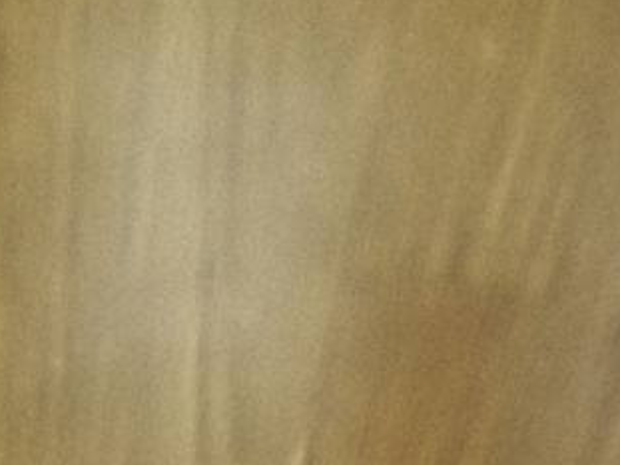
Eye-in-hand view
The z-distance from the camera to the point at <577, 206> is 160 millimeters.
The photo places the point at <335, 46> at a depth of 150 millimeters.
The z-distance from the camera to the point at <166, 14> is 148 millimeters.
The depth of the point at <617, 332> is 169 millimeters.
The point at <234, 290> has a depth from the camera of 166 millimeters.
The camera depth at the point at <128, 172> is 158 millimeters.
